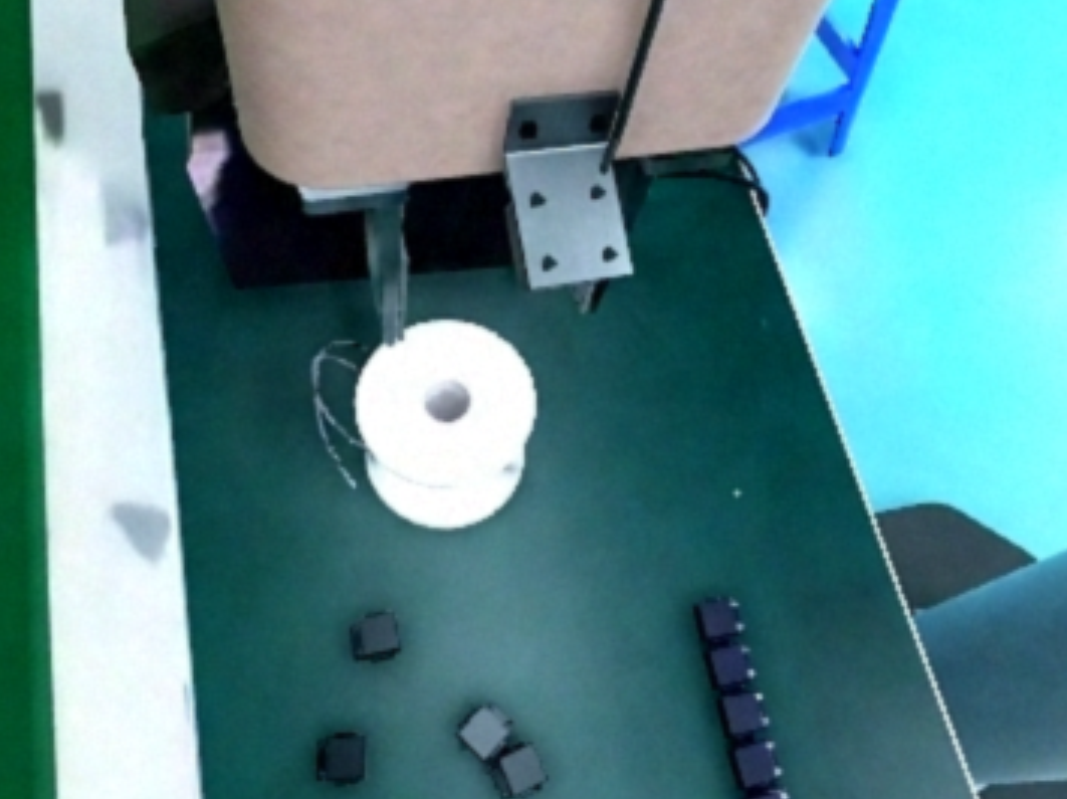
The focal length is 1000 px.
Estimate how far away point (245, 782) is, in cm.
37.7
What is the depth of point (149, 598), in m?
0.396
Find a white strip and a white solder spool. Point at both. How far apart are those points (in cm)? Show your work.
White strip: at (107, 517), depth ≈ 40.7 cm
White solder spool: at (453, 429), depth ≈ 38.3 cm
Offset in the image plane ≈ 15.0 cm
Depth offset = 40.7 - 38.3 = 2.4 cm
Straight-line distance = √(offset in the image plane² + depth offset²) = √(15.0² + 2.4²) = 15.2 cm
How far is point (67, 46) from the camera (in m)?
0.505
